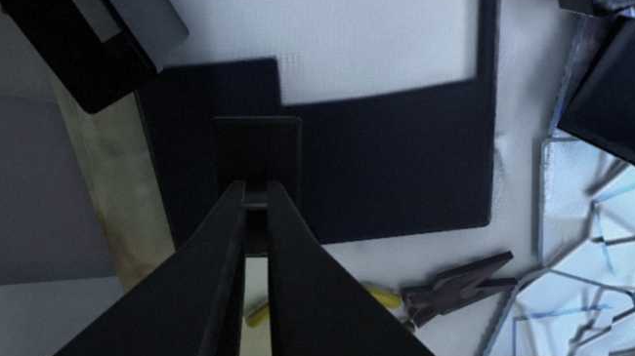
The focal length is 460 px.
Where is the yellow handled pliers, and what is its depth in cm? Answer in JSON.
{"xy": [452, 290], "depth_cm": 20.1}
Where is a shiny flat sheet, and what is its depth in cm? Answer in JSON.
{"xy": [545, 296], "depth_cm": 20.3}
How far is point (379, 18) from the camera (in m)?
0.160
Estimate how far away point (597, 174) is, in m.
0.180
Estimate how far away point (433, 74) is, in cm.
16.7
